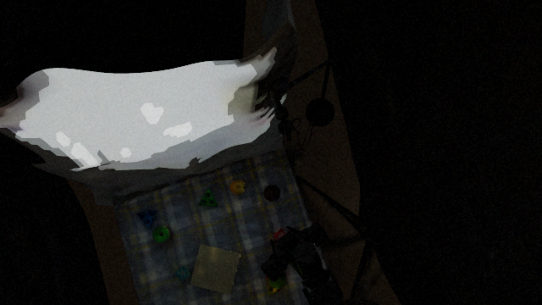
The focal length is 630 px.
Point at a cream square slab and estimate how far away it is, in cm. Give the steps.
Location: (221, 275)
Edge pixels: (195, 264), (236, 274)
Apparent size = sqrt((236 - 195)^2 + (274 - 264)^2) = 42 px
Physical size ≈ 10.9 cm
Distance from the camera = focal length * physical size / apparent size = 630 * 10.9 / 42 = 163.5 cm
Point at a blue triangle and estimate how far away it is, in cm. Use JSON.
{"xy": [151, 217], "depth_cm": 172.0}
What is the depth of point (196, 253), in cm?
170.3
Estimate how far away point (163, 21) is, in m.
1.11
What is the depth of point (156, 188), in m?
1.75
